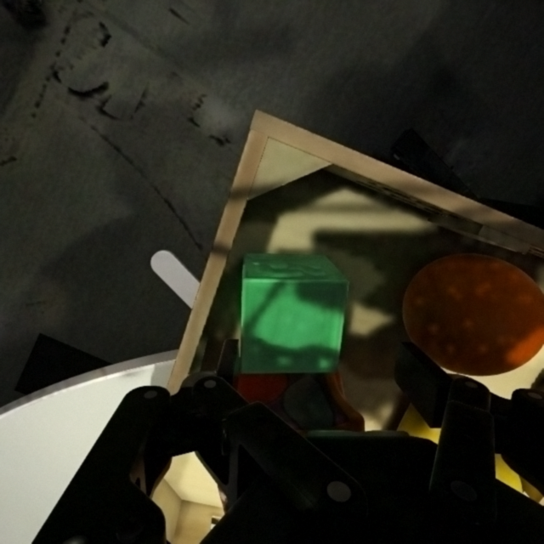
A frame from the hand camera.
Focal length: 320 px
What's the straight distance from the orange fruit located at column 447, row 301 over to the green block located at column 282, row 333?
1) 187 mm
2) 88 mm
2
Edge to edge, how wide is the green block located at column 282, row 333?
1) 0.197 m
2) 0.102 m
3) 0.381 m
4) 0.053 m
4
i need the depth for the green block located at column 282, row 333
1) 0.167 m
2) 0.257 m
1
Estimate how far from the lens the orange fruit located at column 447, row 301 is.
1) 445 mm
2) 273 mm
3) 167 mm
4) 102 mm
3
